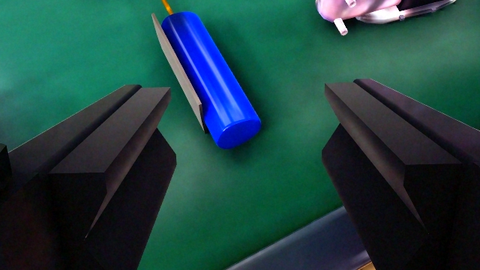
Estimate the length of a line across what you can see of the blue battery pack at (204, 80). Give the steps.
Real size ~ 6.5 cm
Opposite edges: (167, 16), (242, 143)
Size in pixels = sqrt((242 - 167)**2 + (143 - 16)**2) = 147 px
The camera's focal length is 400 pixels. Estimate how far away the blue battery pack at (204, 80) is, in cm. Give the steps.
Depth = focal length * real size / size in pixels = 400 * 6.5 / 147 = 17.7 cm
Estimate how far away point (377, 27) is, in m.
0.198
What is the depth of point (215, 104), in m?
0.156
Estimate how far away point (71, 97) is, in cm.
18.4
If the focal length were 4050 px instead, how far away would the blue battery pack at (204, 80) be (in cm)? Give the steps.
Depth = focal length * real size / size in pixels = 4050 * 6.5 / 147 = 179.1 cm
